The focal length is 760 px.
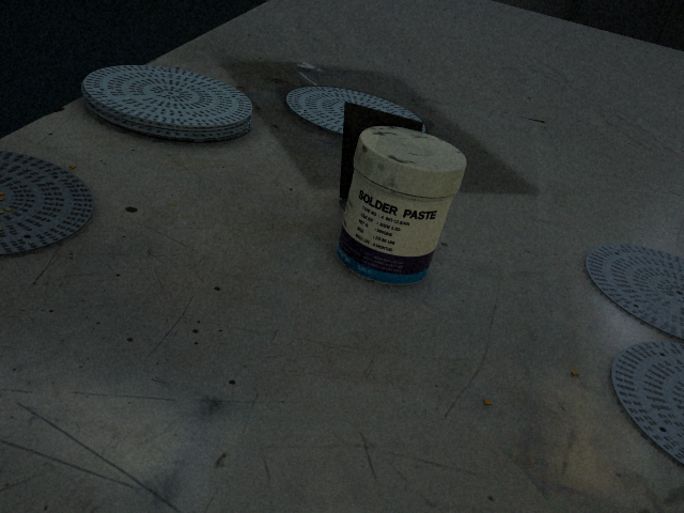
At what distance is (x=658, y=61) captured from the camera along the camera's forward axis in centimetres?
130.6

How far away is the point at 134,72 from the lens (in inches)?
24.17

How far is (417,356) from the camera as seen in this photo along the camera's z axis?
1.251 ft

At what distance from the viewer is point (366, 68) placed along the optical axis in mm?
840

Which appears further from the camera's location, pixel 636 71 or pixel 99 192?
pixel 636 71

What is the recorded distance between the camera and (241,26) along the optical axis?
2.897 feet

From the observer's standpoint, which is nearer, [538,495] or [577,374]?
[538,495]

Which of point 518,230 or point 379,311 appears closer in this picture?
point 379,311

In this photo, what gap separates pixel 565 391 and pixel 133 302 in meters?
0.220

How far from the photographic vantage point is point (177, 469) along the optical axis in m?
0.283

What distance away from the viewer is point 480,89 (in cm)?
87.3

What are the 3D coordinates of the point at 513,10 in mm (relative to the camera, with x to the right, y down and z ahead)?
(328, -472, 1449)

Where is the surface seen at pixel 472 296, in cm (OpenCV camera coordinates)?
(7.7, 2.4, 44.7)

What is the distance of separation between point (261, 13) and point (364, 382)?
720 millimetres

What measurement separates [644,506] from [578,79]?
81.7 cm

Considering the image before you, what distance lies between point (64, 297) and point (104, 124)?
224 millimetres

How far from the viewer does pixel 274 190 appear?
0.514 meters

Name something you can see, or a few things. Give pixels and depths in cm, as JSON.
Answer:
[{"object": "round board", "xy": [661, 286], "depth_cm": 51.0}, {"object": "solder paste jar", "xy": [387, 245], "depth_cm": 42.1}]
